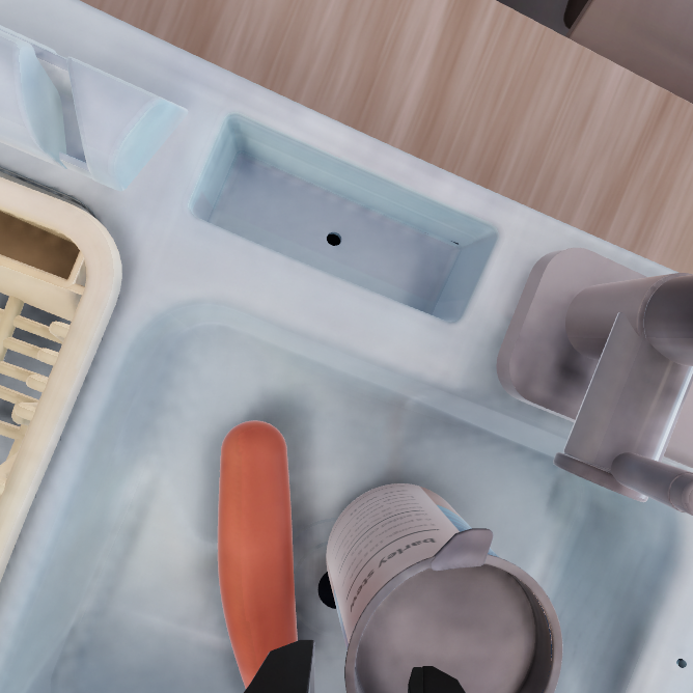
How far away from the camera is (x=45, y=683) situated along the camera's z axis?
224mm

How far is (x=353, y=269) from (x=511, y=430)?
87 millimetres

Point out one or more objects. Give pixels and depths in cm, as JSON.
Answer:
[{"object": "yellow dish rack", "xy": [48, 268], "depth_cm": 21.0}, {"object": "grey faucet handle", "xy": [654, 476], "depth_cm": 12.7}, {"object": "orange-red carrot", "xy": [264, 472], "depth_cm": 21.6}]

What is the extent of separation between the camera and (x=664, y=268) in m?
0.20

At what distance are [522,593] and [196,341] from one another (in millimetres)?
146

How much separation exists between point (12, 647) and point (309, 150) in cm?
18.3

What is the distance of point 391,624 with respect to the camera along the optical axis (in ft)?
0.58

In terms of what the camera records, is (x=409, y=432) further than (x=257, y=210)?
Yes

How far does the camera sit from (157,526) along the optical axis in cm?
23.9

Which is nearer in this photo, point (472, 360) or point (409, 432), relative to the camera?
point (472, 360)

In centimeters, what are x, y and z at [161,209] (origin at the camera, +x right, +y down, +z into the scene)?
(-5.6, -4.2, 18.2)

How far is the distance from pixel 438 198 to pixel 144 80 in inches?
3.79

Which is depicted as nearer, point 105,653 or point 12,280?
point 12,280

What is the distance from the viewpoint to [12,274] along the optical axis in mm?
176

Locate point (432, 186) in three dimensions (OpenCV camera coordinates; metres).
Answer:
(0.028, -0.052, 0.193)

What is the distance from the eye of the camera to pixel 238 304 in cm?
18.9

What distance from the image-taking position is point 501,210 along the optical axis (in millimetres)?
196

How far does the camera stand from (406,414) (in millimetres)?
246
